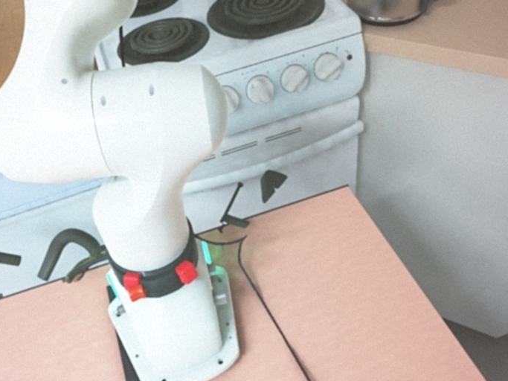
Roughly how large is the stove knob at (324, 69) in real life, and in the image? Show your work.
Real size ≈ 5.3 cm
Endpoints: (317, 77), (337, 57)
Apparent size = √((337 − 317)² + (77 − 57)²) = 28 px
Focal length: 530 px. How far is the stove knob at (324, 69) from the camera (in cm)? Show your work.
Distance from the camera = focal length × real size / apparent size = 530 × 5.3 / 28 = 100.3 cm
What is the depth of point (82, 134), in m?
0.506
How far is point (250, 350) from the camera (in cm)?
75.1
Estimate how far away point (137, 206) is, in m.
0.584
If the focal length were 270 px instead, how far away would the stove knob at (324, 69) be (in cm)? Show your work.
Distance from the camera = focal length × real size / apparent size = 270 × 5.3 / 28 = 51.1 cm
